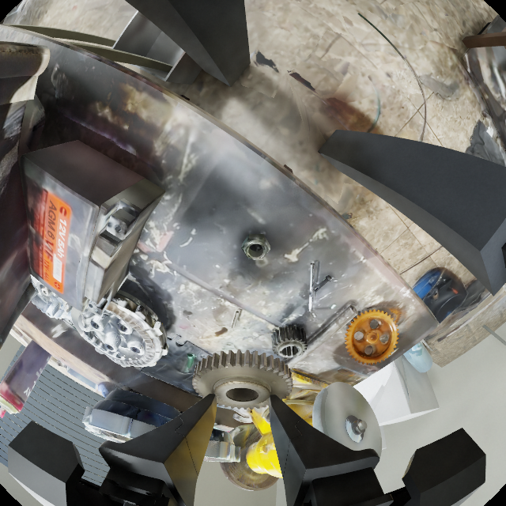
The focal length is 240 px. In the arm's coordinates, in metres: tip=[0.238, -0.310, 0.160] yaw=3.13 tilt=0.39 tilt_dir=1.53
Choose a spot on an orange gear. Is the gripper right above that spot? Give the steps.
Orange gear: at (360, 320)
Going straight down, the gripper lands at: (249, 289)
Error right in the picture ≈ 0.117 m
Error up in the picture ≈ -0.036 m
Picture right, in the arm's axes = (cos(yaw), sin(yaw)) = (cos(3.13), sin(3.13)) = (-1.000, 0.012)
Picture up, in the arm's axes = (-sin(yaw), cos(yaw)) = (-0.012, -1.000)
Move = error right * picture right + error up * picture up = 0.117 * (-1.000, 0.012) + (-0.036) * (-0.012, -1.000) = (-0.117, 0.037) m
Target = tip + move = (0.238, -0.310) + (-0.117, 0.037) = (0.121, -0.273) m
Length of the move = sqrt((-0.117)^2 + 0.037^2) = 0.123 m
Lined up (within 0.02 m)? 0.123 >= 0.02, so no
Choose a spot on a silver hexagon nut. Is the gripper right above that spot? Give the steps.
Silver hexagon nut: at (245, 246)
Going straight down, the gripper lands at: (249, 289)
Error right in the picture ≈ -0.004 m
Error up in the picture ≈ 0.051 m
Picture right, in the arm's axes = (cos(yaw), sin(yaw)) = (cos(3.13), sin(3.13)) = (-1.000, 0.012)
Picture up, in the arm's axes = (-sin(yaw), cos(yaw)) = (-0.012, -1.000)
Move = error right * picture right + error up * picture up = -0.004 * (-1.000, 0.012) + 0.051 * (-0.012, -1.000) = (0.003, -0.051) m
Target = tip + move = (0.238, -0.310) + (0.003, -0.051) = (0.241, -0.361) m
Length of the move = sqrt(0.003^2 + (-0.051)^2) = 0.051 m
Lined up (within 0.02 m)? 0.051 >= 0.02, so no
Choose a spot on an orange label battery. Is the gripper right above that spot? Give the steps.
Orange label battery: at (111, 213)
Going straight down, the gripper lands at: (249, 289)
Error right in the picture ≈ -0.081 m
Error up in the picture ≈ 0.099 m
Picture right, in the arm's axes = (cos(yaw), sin(yaw)) = (cos(3.13), sin(3.13)) = (-1.000, 0.012)
Picture up, in the arm's axes = (-sin(yaw), cos(yaw)) = (-0.012, -1.000)
Move = error right * picture right + error up * picture up = -0.081 * (-1.000, 0.012) + 0.099 * (-0.012, -1.000) = (0.080, -0.100) m
Target = tip + move = (0.238, -0.310) + (0.080, -0.100) = (0.318, -0.410) m
Length of the move = sqrt(0.080^2 + (-0.100)^2) = 0.128 m
Lined up (within 0.02 m)? 0.128 >= 0.02, so no
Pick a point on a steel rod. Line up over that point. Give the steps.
Steel rod: at (320, 337)
Going straight down, the gripper lands at: (249, 289)
Error right in the picture ≈ 0.077 m
Error up in the picture ≈ -0.060 m
Picture right, in the arm's axes = (cos(yaw), sin(yaw)) = (cos(3.13), sin(3.13)) = (-1.000, 0.012)
Picture up, in the arm's axes = (-sin(yaw), cos(yaw)) = (-0.012, -1.000)
Move = error right * picture right + error up * picture up = 0.077 * (-1.000, 0.012) + (-0.060) * (-0.012, -1.000) = (-0.076, 0.061) m
Target = tip + move = (0.238, -0.310) + (-0.076, 0.061) = (0.162, -0.249) m
Length of the move = sqrt((-0.076)^2 + 0.061^2) = 0.097 m
Lined up to begin with (within 0.02 m)? 0.097 >= 0.02, so no
